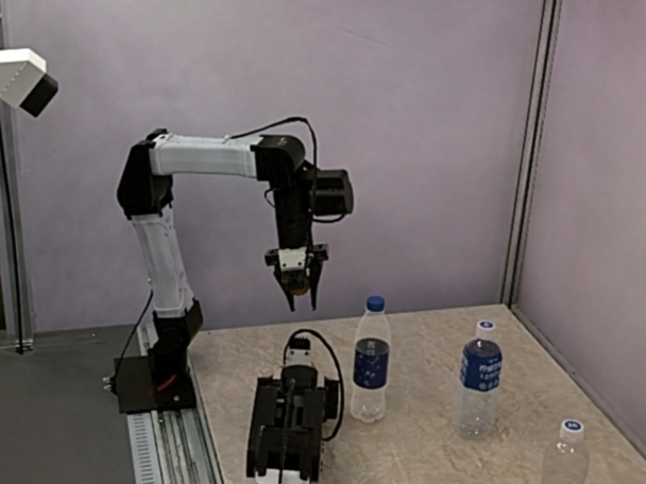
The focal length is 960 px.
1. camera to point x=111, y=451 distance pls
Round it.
5 ft
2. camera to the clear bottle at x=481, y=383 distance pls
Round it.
5 ft
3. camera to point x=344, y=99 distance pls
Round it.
6 ft
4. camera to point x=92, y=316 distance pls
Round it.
6 ft
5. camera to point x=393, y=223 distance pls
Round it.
7 ft
